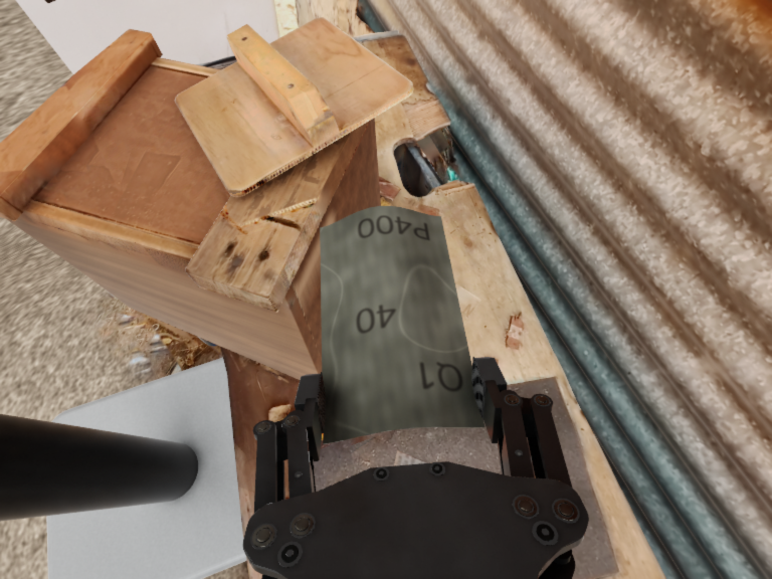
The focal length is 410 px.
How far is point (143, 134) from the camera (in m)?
0.335
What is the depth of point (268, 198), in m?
0.274
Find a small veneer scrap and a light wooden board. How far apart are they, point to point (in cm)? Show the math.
Small veneer scrap: pixel (515, 333), depth ~ 48.1 cm
Light wooden board: pixel (309, 110), depth ~ 26.2 cm
Offset across the image ~ 25.7 cm
Depth offset = 48.1 - 26.2 = 21.9 cm
Total distance = sqrt(offset across the image**2 + depth offset**2) = sqrt(25.7**2 + 21.9**2) = 33.8 cm
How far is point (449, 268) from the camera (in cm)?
20.8
